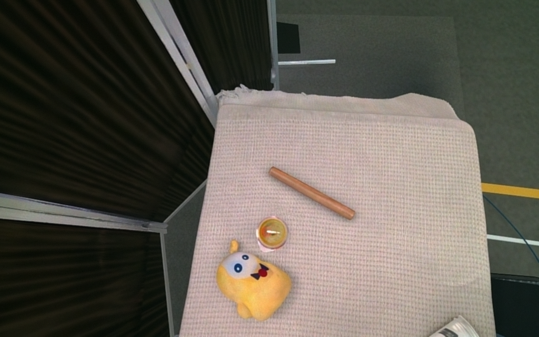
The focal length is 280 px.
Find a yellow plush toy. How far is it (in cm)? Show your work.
Location: (259, 278)
Opposite edges: (219, 265), (279, 305)
Apparent size = √((279 - 219)² + (305 - 265)²) = 72 px
Real size ≈ 15.8 cm
Distance from the camera = focal length · real size / apparent size = 280 · 15.8 / 72 = 61.4 cm
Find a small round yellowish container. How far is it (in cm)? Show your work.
Location: (272, 234)
Opposite edges: (256, 238), (288, 227)
Apparent size = √((288 - 256)² + (238 - 227)²) = 34 px
Real size ≈ 8.4 cm
Distance from the camera = focal length · real size / apparent size = 280 · 8.4 / 34 = 69.2 cm
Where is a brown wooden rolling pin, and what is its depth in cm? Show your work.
Location: (333, 204)
Opposite edges: (270, 170), (353, 216)
Apparent size = √((353 - 270)² + (216 - 170)²) = 95 px
Real size ≈ 23.9 cm
Distance from the camera = focal length · real size / apparent size = 280 · 23.9 / 95 = 70.4 cm
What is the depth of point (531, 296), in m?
0.672
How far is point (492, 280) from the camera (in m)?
0.804
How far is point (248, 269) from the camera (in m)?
0.619
